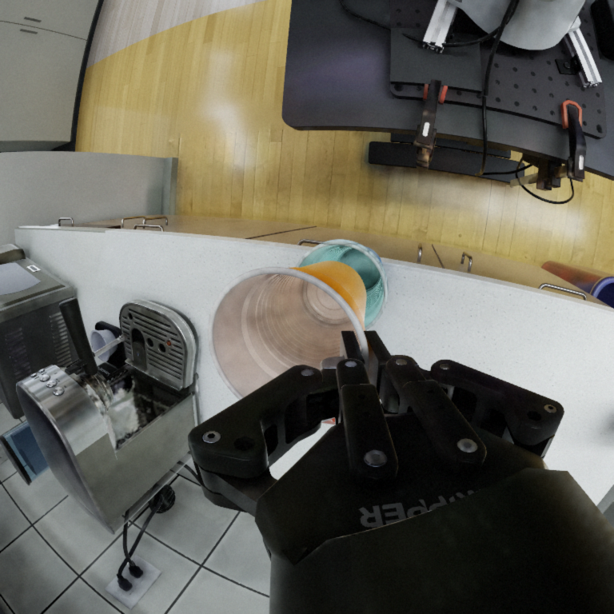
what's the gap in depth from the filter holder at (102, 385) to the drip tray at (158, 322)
0.120 m.

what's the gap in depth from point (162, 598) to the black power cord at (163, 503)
0.164 m.

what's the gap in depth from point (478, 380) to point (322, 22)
0.214 m.

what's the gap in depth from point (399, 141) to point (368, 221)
0.232 m.

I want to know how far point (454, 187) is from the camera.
1.050 m.

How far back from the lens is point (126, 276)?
0.566 m.

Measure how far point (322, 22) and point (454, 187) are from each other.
0.909 m.

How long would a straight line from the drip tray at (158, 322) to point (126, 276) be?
0.152 m.

